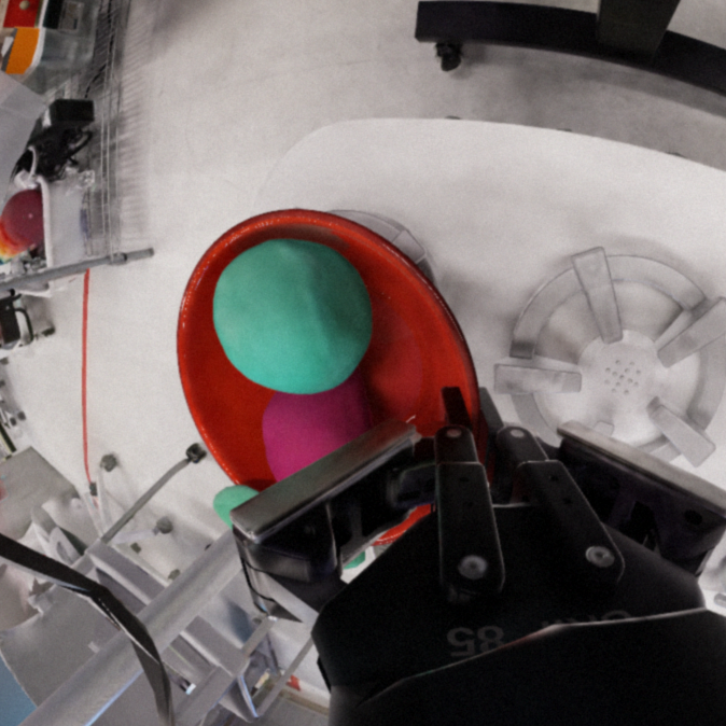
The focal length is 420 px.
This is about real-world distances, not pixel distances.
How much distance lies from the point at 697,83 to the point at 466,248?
50.9 centimetres

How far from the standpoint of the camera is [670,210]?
16.6cm

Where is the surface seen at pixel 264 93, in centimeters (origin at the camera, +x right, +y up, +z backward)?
(-20.1, 54.1, -70.0)

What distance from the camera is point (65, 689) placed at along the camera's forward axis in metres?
0.123

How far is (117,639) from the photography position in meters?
0.161

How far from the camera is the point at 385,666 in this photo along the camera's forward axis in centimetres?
5.4

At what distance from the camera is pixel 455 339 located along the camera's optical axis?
0.137 m

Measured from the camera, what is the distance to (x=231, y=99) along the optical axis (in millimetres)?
736

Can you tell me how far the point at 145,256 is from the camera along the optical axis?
999 millimetres

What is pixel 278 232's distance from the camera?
0.547ft

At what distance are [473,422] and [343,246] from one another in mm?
92

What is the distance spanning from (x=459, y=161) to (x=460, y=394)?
0.452 ft

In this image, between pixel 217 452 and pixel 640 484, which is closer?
pixel 640 484

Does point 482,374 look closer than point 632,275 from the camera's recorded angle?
No

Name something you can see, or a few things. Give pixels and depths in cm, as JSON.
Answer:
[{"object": "green plushie", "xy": [305, 295], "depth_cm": 14.9}]

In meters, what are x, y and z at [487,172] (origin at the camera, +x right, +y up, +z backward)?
(0.067, 0.105, -0.205)

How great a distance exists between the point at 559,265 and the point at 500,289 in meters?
0.037

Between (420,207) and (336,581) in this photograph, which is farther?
(420,207)
